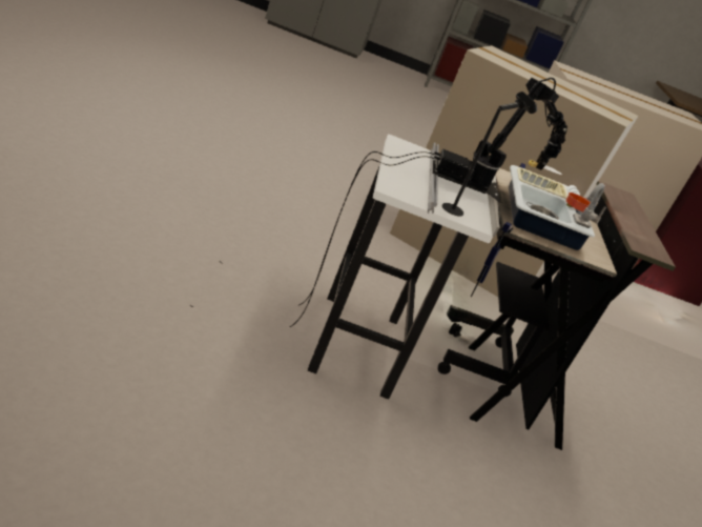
**Question:** What's the range from the camera to the surface at 352,264?
**Answer:** 236 centimeters

**Question:** please estimate depth for the toy sink seen at 566,236
**Answer:** 232 centimeters

**Question:** quick q: the surface at 501,107 under 500 centimeters from the cam?
**Answer:** yes

